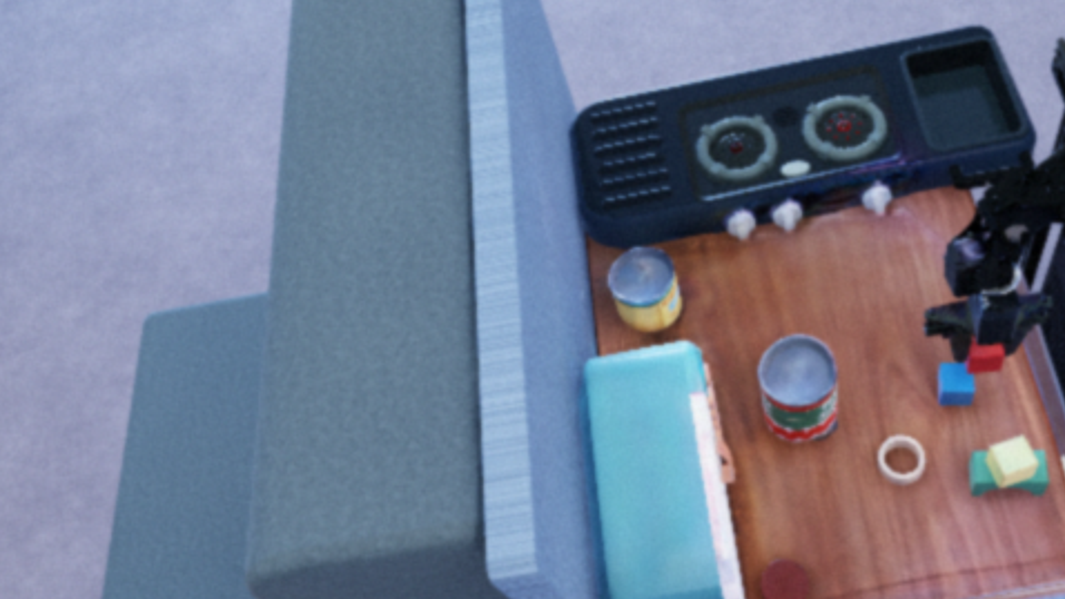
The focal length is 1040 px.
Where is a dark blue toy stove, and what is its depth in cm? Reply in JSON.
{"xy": [887, 96], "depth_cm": 108.4}
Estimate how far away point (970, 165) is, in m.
1.047
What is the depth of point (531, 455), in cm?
63.6
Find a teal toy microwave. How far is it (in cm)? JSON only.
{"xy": [685, 517], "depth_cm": 77.1}
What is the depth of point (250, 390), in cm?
137.5
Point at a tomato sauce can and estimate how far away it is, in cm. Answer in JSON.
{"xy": [794, 375], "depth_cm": 90.8}
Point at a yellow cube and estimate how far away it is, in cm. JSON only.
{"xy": [1023, 462], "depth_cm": 85.6}
